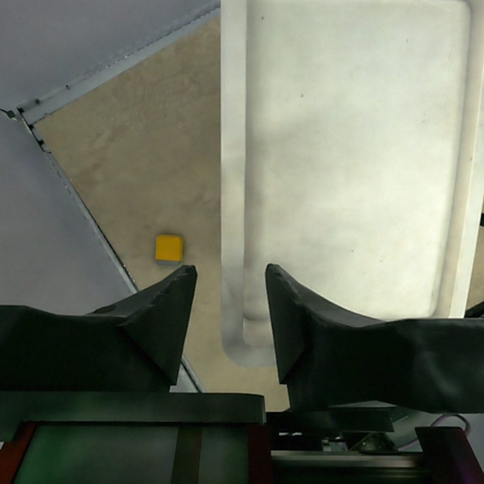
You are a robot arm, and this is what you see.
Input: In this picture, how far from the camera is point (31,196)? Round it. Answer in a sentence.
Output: The picture puts point (31,196) at a depth of 0.35 m.
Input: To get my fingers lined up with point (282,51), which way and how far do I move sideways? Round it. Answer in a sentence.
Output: The left/right gap between the gripper fingers and point (282,51) measures 0.04 m to the right.
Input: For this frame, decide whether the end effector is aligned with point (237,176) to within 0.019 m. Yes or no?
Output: no
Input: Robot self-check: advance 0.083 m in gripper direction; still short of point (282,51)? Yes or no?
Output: yes
